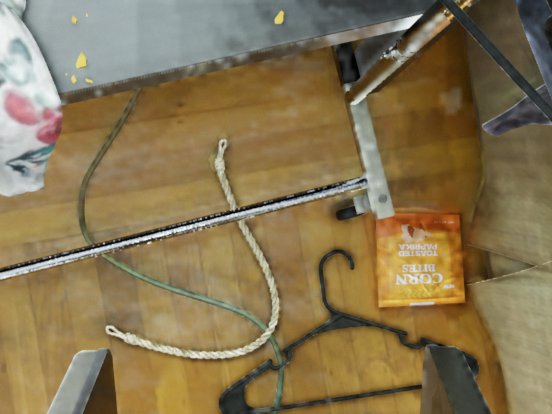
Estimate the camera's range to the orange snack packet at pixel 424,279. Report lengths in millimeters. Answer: approximately 1112 millimeters
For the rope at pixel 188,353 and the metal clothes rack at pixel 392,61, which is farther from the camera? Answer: the rope
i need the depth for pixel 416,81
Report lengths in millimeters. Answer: approximately 1151 millimeters
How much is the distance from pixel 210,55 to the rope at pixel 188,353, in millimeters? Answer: approximately 563 millimeters
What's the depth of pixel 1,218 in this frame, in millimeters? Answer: approximately 1086 millimeters
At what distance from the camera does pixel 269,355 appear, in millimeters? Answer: approximately 1114 millimeters
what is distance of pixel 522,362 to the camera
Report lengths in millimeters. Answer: approximately 1050 millimeters
